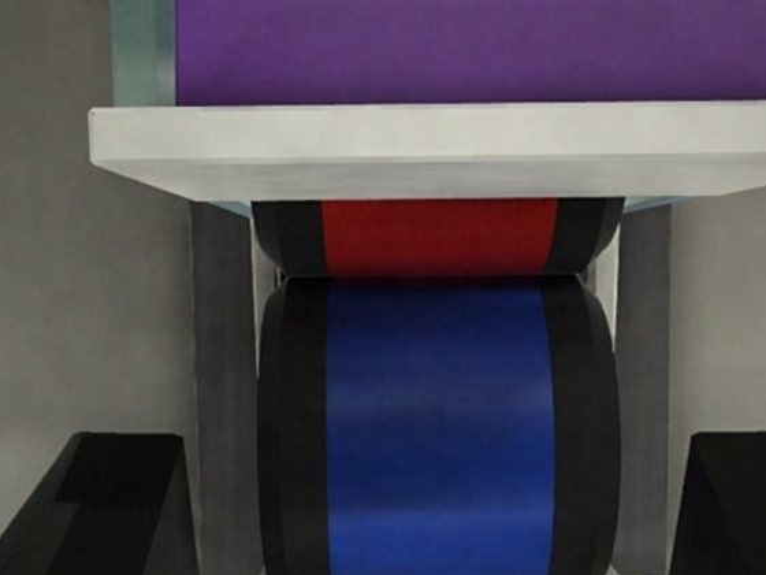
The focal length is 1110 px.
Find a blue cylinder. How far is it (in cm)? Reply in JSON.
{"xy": [379, 482], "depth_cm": 10.8}
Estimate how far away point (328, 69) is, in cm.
7.1
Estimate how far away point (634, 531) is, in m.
0.152
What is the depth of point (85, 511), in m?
0.104
